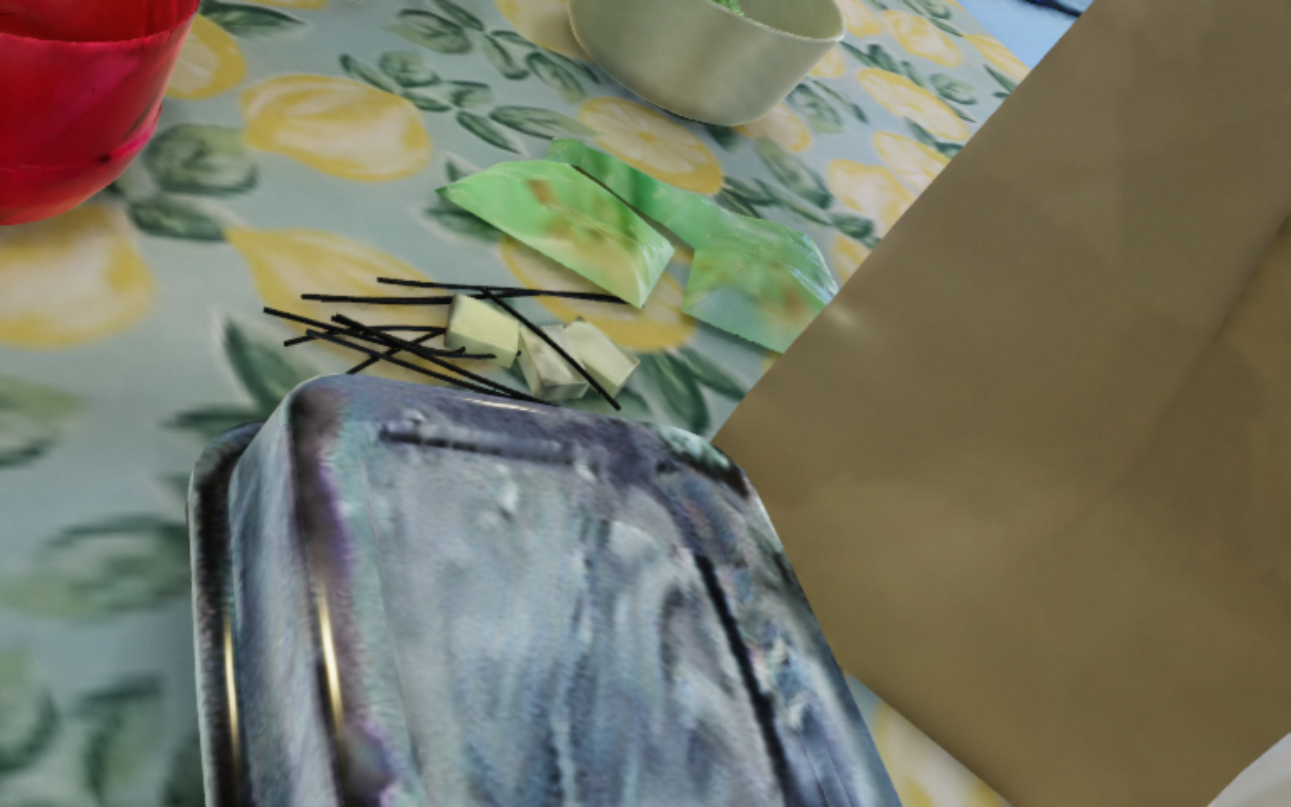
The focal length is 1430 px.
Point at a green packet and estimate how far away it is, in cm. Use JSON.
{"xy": [752, 291], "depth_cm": 57.8}
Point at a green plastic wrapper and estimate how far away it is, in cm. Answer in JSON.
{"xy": [538, 216], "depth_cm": 54.4}
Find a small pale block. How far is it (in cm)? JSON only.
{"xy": [550, 379], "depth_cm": 47.4}
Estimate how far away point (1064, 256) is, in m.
0.364
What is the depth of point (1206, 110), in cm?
33.2
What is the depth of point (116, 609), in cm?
33.7
